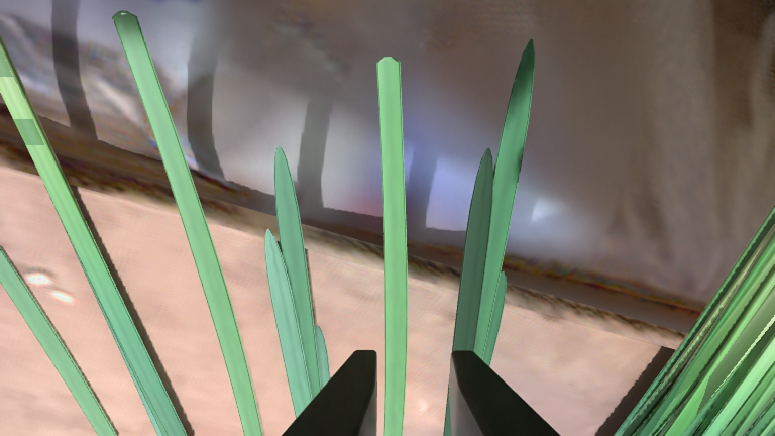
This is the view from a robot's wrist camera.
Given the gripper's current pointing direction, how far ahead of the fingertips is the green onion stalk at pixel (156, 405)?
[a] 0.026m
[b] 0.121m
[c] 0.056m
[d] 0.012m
c
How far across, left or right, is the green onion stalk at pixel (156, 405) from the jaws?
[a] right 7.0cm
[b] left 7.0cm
b
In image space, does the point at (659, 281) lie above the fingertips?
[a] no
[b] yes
b
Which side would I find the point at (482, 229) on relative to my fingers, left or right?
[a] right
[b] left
a
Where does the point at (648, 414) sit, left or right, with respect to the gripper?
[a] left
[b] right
b
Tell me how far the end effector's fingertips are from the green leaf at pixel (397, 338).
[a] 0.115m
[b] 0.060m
b
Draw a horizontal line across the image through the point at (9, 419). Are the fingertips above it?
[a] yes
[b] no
a
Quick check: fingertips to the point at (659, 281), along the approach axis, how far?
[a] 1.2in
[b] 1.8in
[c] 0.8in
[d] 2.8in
d
